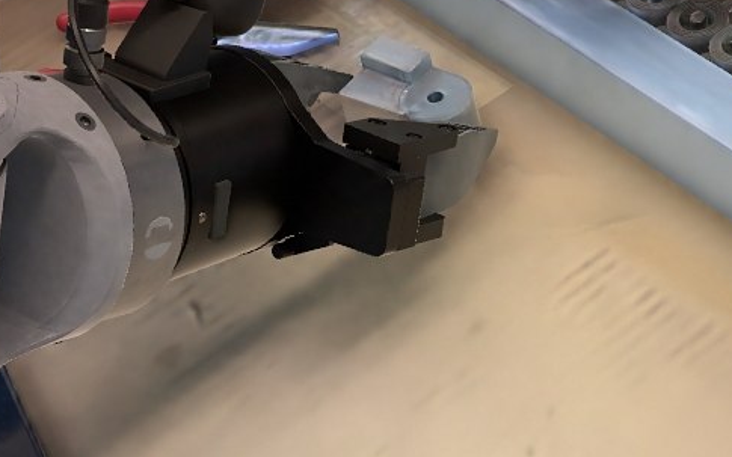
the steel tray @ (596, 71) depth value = 1.012 m.
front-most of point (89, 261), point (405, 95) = Point (89, 261).
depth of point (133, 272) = 0.891 m.
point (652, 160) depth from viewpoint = 1.015 m.
